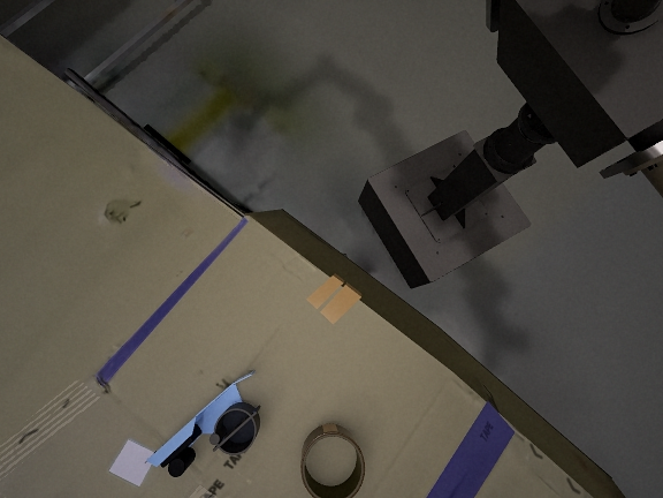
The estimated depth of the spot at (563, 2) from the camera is 465 millimeters.
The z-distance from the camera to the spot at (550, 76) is 537 millimeters.
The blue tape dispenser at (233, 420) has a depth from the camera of 544 millimeters.
